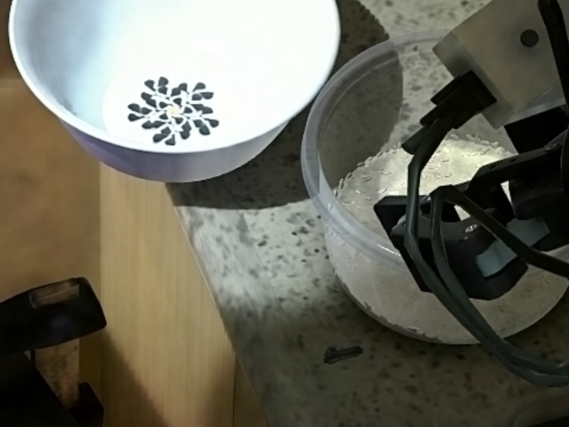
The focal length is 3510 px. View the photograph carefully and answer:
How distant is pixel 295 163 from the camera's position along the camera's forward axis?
5.281 ft

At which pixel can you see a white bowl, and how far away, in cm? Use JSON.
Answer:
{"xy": [214, 63], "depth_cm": 163.7}

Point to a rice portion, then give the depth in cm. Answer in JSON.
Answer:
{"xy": [373, 175], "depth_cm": 158.9}

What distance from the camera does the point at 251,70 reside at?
1.629 metres

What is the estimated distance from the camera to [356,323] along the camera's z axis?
1553 mm

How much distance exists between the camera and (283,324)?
1.551 meters

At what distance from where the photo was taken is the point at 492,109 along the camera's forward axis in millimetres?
1218

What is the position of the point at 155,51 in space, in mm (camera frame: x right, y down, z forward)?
(-60, -76, 1639)

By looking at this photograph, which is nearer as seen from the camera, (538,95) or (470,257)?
(538,95)

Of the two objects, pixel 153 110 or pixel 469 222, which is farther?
pixel 153 110

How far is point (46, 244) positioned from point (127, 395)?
0.108 meters

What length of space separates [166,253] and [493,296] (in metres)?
0.508

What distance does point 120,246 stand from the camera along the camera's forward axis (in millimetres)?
1897

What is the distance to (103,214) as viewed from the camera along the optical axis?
1918 millimetres

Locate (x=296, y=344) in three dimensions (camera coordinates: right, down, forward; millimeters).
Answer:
(5, 58, 1545)

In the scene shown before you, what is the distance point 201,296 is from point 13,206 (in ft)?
0.650

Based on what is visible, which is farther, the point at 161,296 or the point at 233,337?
the point at 161,296

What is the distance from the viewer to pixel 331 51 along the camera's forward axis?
61.65 inches

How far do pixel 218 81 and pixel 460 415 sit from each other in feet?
0.699
